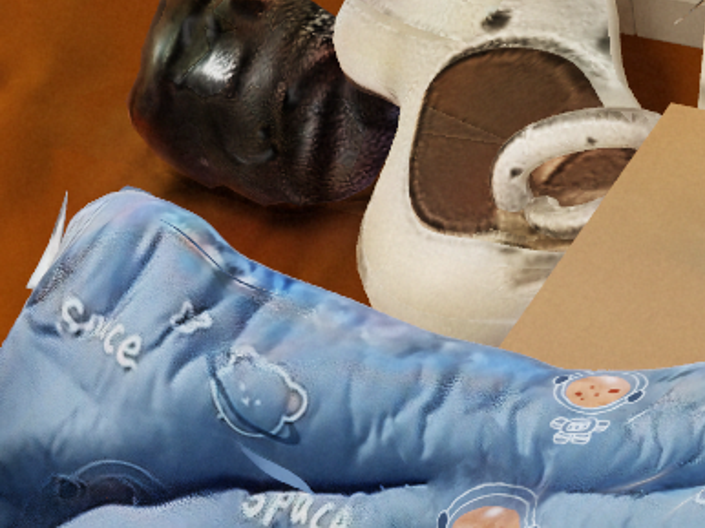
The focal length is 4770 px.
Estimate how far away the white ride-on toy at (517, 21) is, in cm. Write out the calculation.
True size ≈ 22.4 cm
Opposite edges: (334, 42), (617, 11)
Size in the image = √((617 - 334)² + (42 - 11)²) = 285 px
Depth = focal length × true size / size in the image = 4770 × 22.4 / 285 = 374.9 cm
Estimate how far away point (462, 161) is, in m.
3.604
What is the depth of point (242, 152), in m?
3.821
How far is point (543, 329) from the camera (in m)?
2.961
